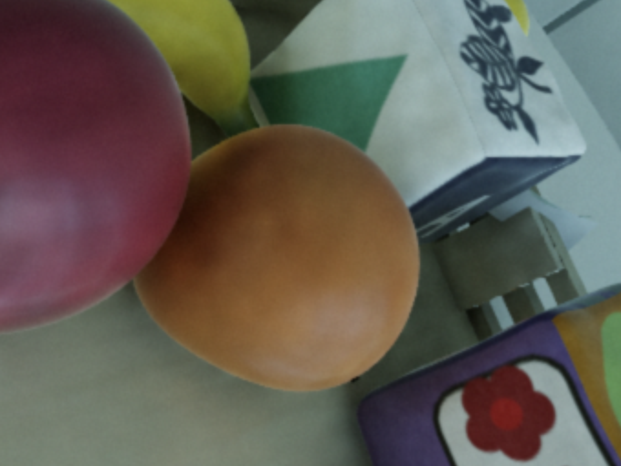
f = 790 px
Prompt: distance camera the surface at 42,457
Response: It's about 181 millimetres away.

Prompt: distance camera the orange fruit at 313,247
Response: It's about 181 millimetres away.

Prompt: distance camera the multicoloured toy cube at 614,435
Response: It's about 215 millimetres away.

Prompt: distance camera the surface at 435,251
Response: It's about 342 millimetres away.

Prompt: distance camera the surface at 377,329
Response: It's about 193 millimetres away.

